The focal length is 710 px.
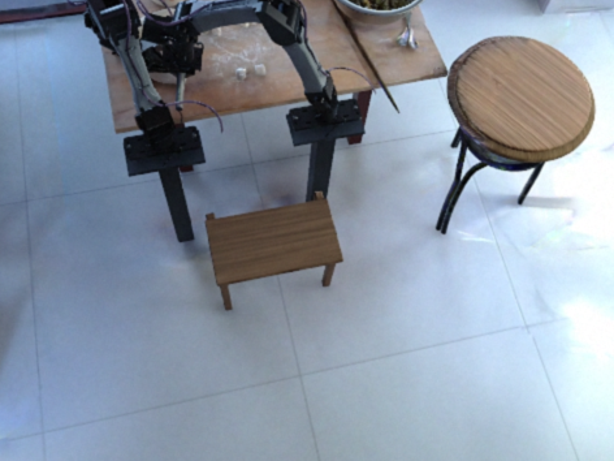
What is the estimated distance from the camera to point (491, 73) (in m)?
2.07

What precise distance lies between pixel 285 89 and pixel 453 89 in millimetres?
493

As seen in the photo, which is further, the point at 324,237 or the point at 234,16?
the point at 324,237

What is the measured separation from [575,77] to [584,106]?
0.333ft

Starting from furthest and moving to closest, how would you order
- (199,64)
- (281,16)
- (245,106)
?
1. (245,106)
2. (199,64)
3. (281,16)

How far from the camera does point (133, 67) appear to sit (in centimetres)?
172.4

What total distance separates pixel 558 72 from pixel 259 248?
1.03 meters

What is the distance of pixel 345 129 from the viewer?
2.02m

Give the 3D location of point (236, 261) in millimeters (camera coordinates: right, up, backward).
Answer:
(-210, -90, -2102)

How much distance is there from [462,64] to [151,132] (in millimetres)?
925

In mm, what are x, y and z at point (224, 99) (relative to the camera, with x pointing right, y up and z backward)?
(-240, 381, -2064)

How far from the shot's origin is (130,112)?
2.03m

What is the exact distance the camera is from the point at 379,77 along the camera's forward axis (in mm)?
2103

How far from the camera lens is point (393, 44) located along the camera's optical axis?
2.18 metres

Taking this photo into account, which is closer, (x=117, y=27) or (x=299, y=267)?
(x=117, y=27)

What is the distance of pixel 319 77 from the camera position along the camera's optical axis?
1.83m

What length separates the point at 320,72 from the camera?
1.83 m

